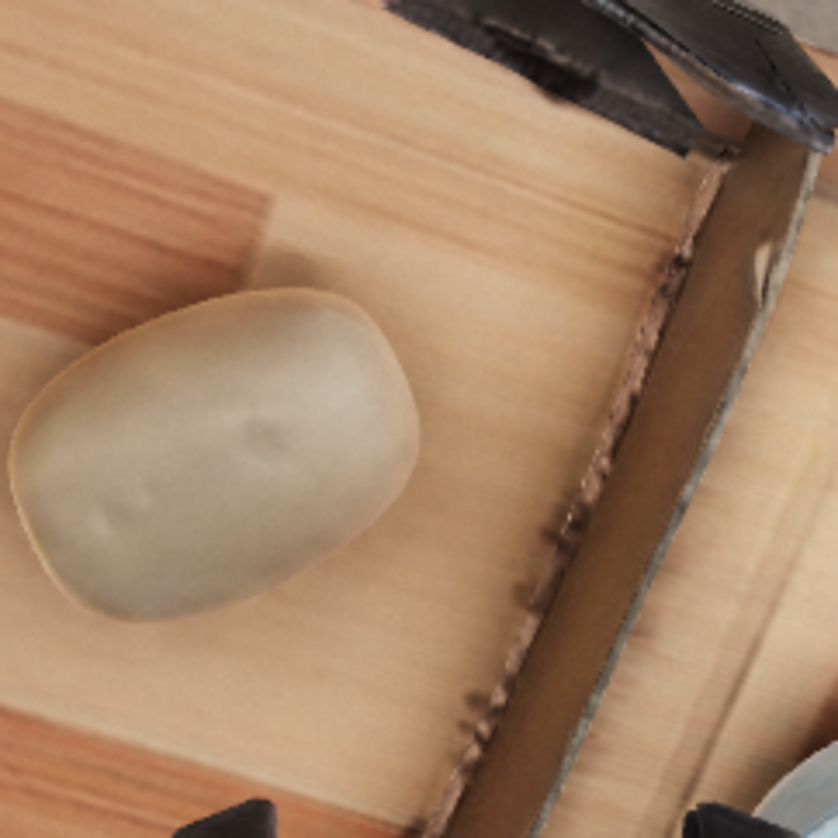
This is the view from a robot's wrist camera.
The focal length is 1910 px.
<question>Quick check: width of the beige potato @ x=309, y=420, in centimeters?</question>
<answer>5.3 centimeters</answer>
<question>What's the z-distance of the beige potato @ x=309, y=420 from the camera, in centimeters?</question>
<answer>24.0 centimeters</answer>
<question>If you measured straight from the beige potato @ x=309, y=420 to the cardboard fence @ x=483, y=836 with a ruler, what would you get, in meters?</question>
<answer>0.083 meters</answer>
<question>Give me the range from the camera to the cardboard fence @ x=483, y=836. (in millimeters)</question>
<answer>286 millimeters</answer>
